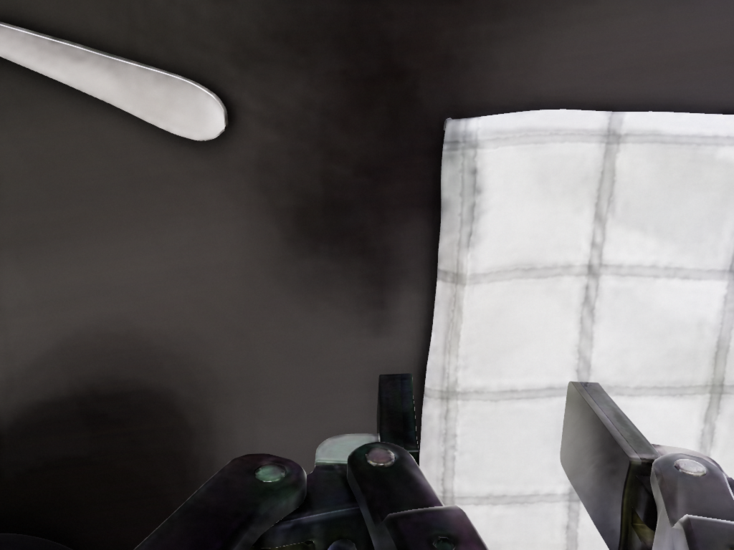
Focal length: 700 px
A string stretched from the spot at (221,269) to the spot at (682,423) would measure 6 in.
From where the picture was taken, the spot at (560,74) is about 7 in away.
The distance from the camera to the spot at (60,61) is 7 in.
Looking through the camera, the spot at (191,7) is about 7 in away.
